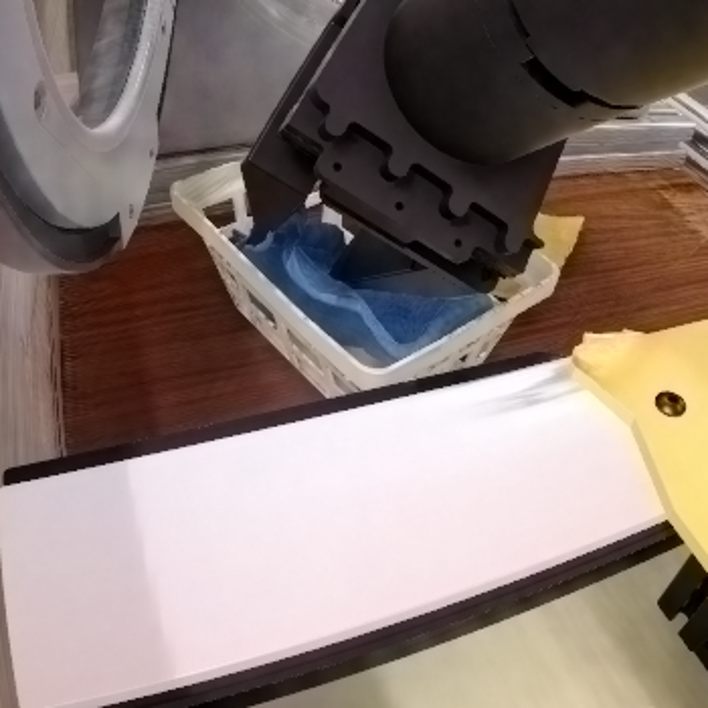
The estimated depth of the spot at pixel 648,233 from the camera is 426 mm.
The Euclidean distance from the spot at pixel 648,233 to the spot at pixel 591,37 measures 334 mm.
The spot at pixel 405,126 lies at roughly 186 mm from the camera.
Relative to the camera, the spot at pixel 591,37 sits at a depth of 123 mm.
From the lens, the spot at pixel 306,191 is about 200 mm away.
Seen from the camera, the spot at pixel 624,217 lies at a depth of 438 mm.
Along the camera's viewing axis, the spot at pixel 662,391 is 180 mm out.
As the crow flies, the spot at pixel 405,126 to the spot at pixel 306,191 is 33 mm.
